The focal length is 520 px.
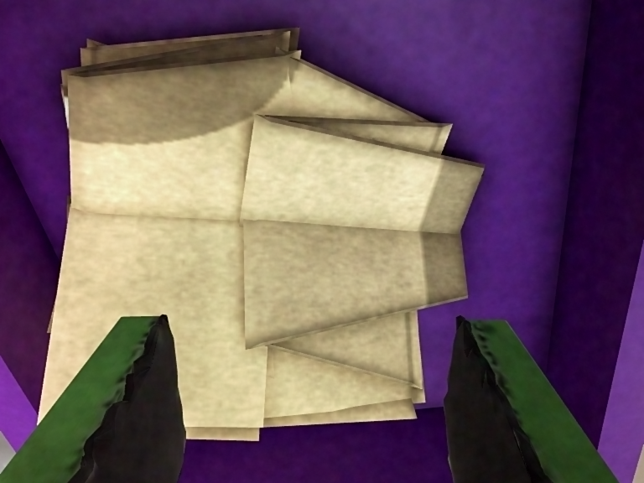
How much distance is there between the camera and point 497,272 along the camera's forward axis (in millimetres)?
277

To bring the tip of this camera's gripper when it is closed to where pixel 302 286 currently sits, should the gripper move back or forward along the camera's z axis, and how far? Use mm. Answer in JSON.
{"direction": "forward", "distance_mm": 142}

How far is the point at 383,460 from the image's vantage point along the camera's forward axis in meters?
0.305

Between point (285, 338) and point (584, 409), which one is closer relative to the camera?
point (285, 338)

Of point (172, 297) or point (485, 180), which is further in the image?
point (485, 180)

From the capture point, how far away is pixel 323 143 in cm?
20.5

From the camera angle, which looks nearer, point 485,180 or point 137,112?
point 137,112

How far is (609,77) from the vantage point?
20.2cm

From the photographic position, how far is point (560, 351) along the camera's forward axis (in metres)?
0.289

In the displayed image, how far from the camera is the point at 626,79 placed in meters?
0.190

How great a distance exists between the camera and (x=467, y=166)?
22.9cm

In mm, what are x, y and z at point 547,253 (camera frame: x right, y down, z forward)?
(118, 6, 271)

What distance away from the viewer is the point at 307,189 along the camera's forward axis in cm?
21.3

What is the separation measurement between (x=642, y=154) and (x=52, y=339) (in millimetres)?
225

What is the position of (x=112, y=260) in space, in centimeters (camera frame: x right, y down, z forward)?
(-8.1, 0.7, 20.2)

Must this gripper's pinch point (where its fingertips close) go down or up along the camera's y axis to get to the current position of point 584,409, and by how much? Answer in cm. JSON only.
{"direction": "down", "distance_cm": 6.5}

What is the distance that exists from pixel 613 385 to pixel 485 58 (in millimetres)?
154

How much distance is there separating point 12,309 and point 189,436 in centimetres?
10.1

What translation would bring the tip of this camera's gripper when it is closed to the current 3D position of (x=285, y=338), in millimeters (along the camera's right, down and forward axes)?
(-13, 18, 135)

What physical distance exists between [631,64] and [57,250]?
0.880 ft

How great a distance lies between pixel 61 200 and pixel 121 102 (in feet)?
0.290

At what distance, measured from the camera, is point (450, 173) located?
0.748 feet

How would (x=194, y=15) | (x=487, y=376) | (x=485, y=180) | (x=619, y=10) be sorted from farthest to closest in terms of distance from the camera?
1. (x=485, y=180)
2. (x=194, y=15)
3. (x=619, y=10)
4. (x=487, y=376)

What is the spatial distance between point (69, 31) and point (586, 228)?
0.239 meters

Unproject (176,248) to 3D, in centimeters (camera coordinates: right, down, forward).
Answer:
(-5.8, 0.3, 20.8)

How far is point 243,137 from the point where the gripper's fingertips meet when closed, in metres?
0.147

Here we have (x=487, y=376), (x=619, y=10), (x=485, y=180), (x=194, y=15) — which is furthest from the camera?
(x=485, y=180)
